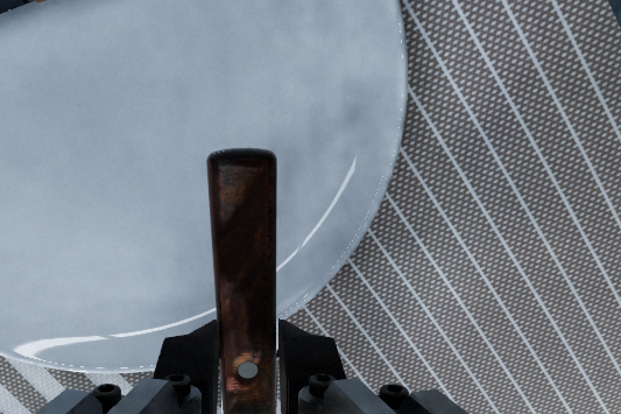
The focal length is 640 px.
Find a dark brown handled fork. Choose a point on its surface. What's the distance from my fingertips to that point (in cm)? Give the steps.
Where the fingertips would meet: pixel (246, 328), depth: about 19.1 cm
Dark brown handled fork: pixel (246, 258), depth: about 17.0 cm
Ahead = object depth - fingertip depth = 17.0 - 19.1 = -2.1 cm
Right of the fingertips: about 0.0 cm
Down from the fingertips: about -2.2 cm
Distance = sqrt(ahead^2 + right^2 + down^2) = sqrt((-2.1)^2 + 0.0^2 + (-2.2)^2) = 3.0 cm
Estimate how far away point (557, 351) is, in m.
0.26
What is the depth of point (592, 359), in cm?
26.4
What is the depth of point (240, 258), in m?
0.17
